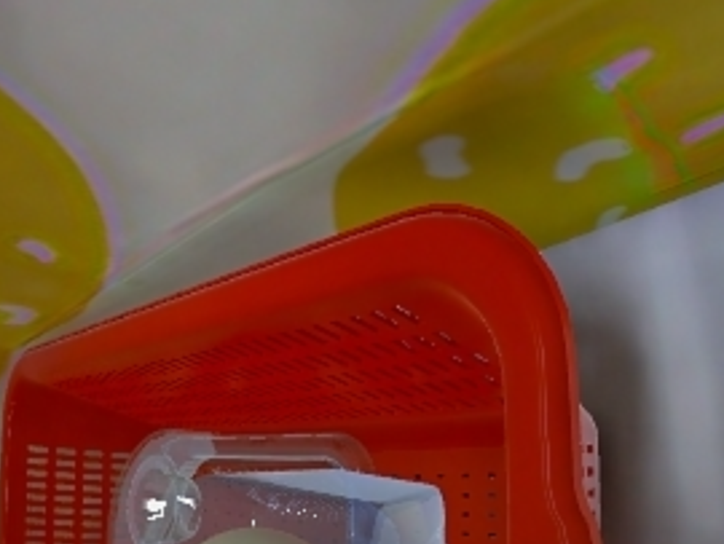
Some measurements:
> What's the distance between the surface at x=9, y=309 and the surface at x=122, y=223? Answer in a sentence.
The distance is about 11 centimeters.
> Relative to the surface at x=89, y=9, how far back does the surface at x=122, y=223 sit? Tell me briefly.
Roughly 9 centimeters.
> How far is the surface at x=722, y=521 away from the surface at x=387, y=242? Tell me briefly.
About 14 centimeters apart.
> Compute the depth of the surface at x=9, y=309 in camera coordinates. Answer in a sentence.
The depth is 28 centimeters.
